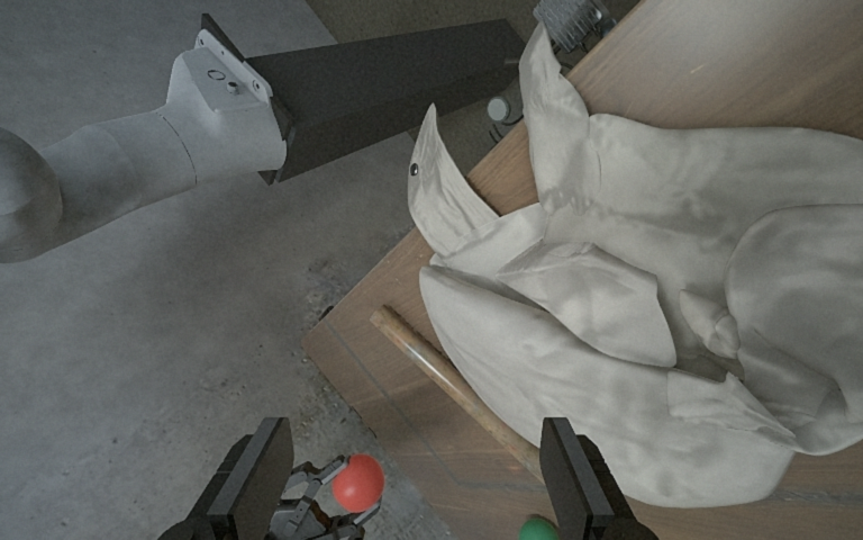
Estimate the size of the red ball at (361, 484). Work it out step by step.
True size ~ 5.4 cm
Opposite edges: (342, 470), (379, 498)
Apparent size = sqrt((379 - 342)**2 + (498 - 470)**2) = 46 px
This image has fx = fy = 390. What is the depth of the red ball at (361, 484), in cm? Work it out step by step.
Distance from the camera = focal length * true size / apparent size = 390 * 5.4 / 46 = 45.8 cm
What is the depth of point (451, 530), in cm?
105.9
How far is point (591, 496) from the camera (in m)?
0.098
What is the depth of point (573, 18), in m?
0.727
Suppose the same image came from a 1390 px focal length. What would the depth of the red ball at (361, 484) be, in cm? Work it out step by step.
Distance from the camera = focal length * true size / apparent size = 1390 * 5.4 / 46 = 163.2 cm
